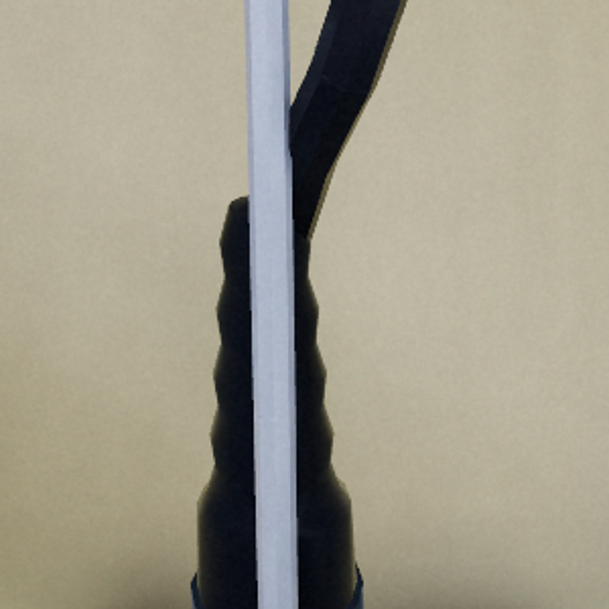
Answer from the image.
<question>Which has the larger depth value, the black cable near (x=337, y=57) or point (x=94, y=342)?</question>
<answer>point (x=94, y=342)</answer>
<question>Would you say point (x=279, y=293) or point (x=413, y=370) is farther from the camera?</question>
<answer>point (x=413, y=370)</answer>
<question>What's the z-distance of point (x=601, y=110) from the camera in cm?</question>
<answer>roughly 19.3 cm</answer>
<question>Is it more than 10 cm from the camera to point (x=557, y=360)? (Y/N)</question>
<answer>Y</answer>
<question>How far from the camera would you say point (x=27, y=183) is in cm?</question>
<answer>roughly 19.5 cm</answer>
<question>How far is point (x=549, y=435) from where the picture was taken in cm?</question>
<answer>roughly 19.3 cm</answer>
<question>How much distance lies between point (x=94, y=342) and the black cable near (x=337, y=57), point to point in cm?</question>
<answer>roughly 12.7 cm</answer>
